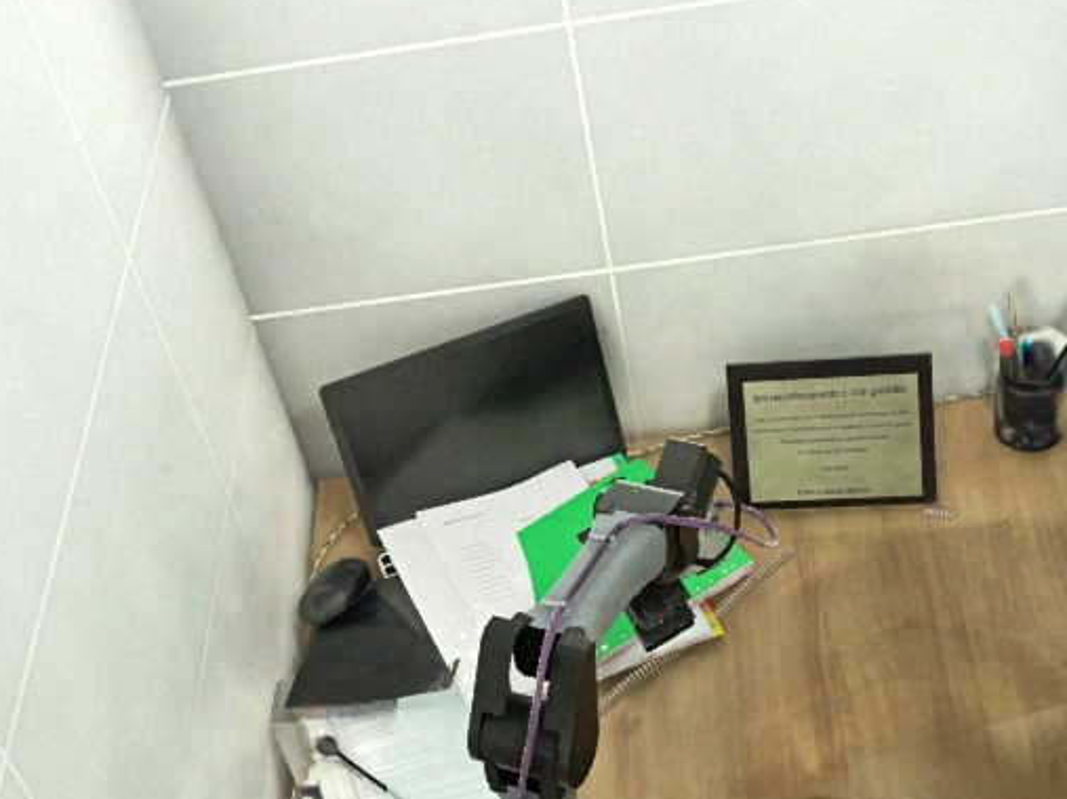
Input: Set the gripper width for the black framed plaque at (777, 459): how wide is it? No need to be exact. Spell it out.
Output: twenty-three centimetres
Input: What's the camera's distance to the black pen holder? No need to be exact. Spell it out.
Output: two hundred four centimetres
Input: Give an estimate of the distance between the black pen holder at (1038, 429) and the open black laptop at (449, 429). No need to be exact. Spell it out.
Output: sixty-nine centimetres
